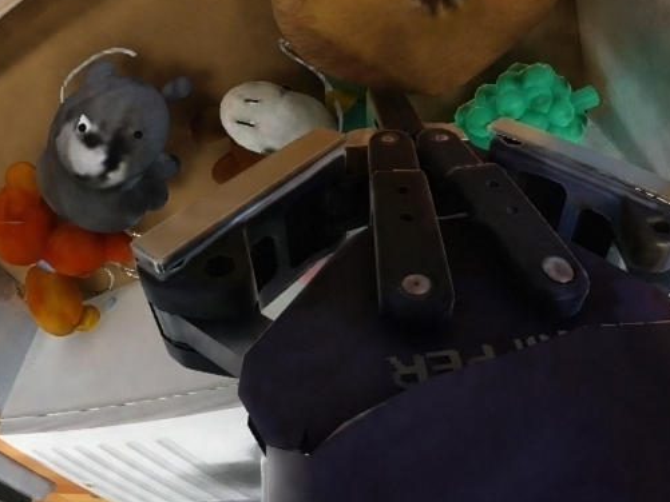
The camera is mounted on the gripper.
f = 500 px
Of the grey plush toy at (104, 139) and the surface at (211, 184), which sits deeper in the scene?
1) the grey plush toy at (104, 139)
2) the surface at (211, 184)
=> 2
Camera-wise, the surface at (428, 70) or the orange plush toy at (46, 301), which is closer?
1) the surface at (428, 70)
2) the orange plush toy at (46, 301)
=> 1
Figure out whether the surface at (15, 363) or the surface at (202, 322) is nearer the camera.
1) the surface at (202, 322)
2) the surface at (15, 363)
=> 1
